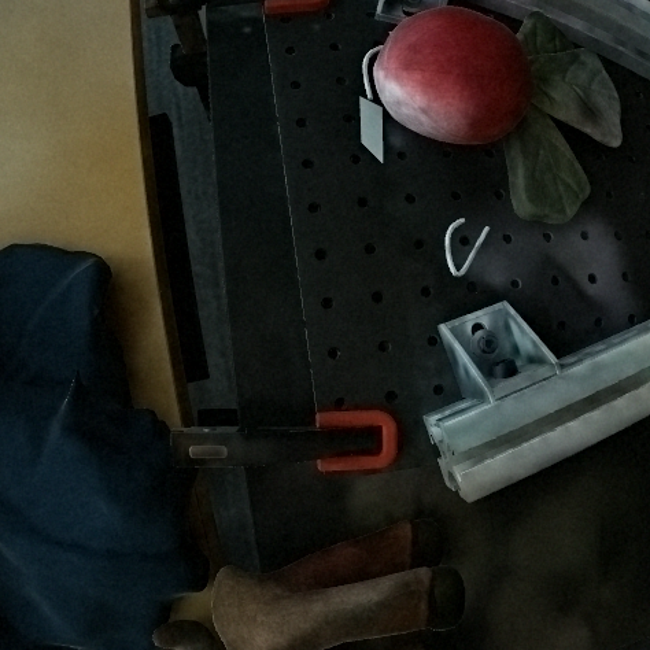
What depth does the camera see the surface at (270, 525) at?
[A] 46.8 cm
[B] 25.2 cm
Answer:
B
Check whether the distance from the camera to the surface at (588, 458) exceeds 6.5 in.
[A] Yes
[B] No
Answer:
A
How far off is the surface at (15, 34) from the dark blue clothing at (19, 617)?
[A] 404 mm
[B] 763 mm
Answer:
A
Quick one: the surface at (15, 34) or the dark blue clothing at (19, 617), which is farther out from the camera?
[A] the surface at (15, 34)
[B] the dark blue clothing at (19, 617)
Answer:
A
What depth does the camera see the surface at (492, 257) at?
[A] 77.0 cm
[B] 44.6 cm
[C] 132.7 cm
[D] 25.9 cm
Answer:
D
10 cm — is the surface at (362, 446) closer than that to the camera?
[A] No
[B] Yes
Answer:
A
